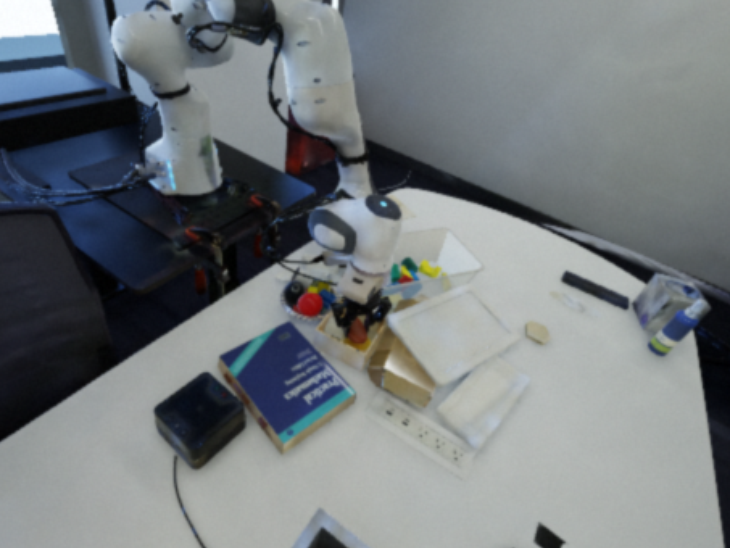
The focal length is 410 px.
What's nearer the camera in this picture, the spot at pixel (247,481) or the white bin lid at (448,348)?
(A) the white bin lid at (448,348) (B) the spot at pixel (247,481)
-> B
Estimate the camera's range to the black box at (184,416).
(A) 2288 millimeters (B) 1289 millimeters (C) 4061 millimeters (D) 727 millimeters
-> D
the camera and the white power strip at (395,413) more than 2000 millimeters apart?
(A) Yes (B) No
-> B
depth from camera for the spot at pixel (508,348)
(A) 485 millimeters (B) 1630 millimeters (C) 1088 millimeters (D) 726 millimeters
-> C
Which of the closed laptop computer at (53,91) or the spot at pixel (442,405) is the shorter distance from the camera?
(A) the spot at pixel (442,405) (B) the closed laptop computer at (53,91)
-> A
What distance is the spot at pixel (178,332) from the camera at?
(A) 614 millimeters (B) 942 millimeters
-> B
